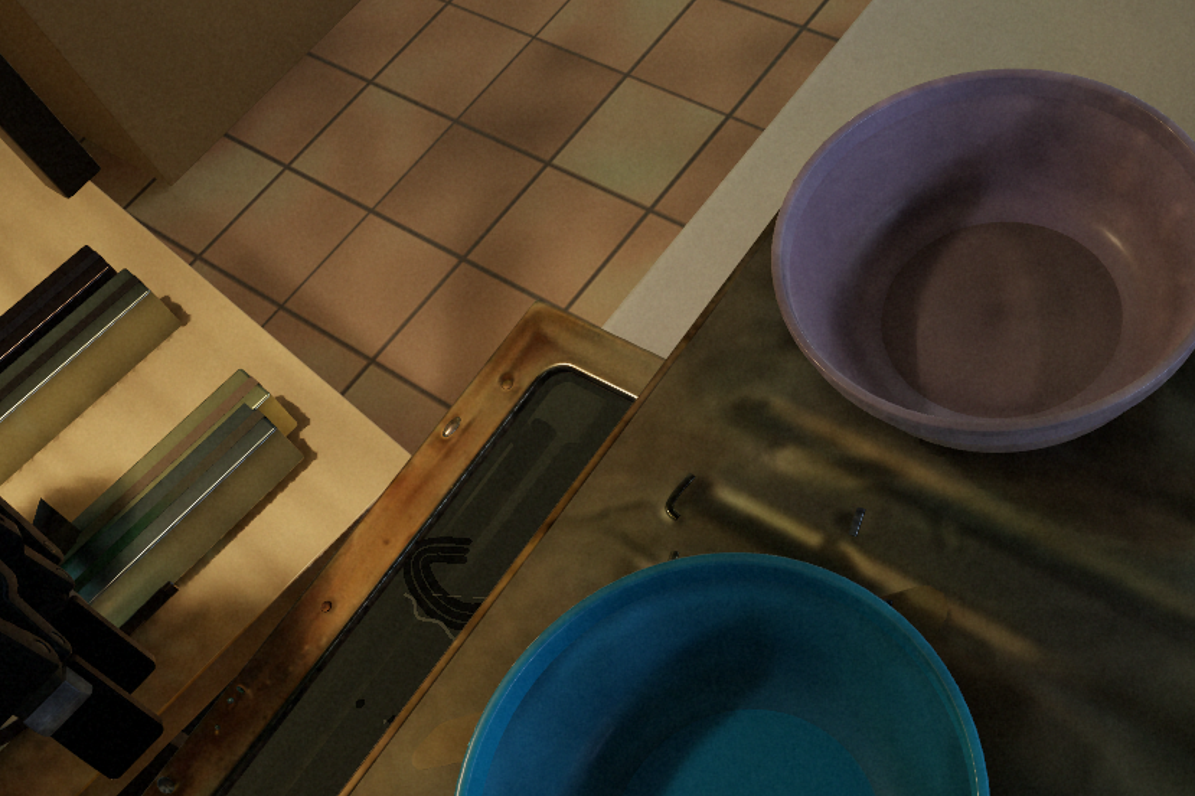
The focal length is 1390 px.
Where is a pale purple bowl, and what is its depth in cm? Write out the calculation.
Location: (1011, 286)
Edges: (821, 376), (1186, 133)
Span in pixels = √((1186 − 821)² + (376 − 133)²) = 438 px
Actual span ≈ 11.8 cm
Depth = focal length × actual span / span in pixels = 1390 × 11.8 / 438 = 37.4 cm
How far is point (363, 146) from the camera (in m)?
2.23
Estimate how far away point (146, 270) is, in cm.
107.1
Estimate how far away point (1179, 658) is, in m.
0.33
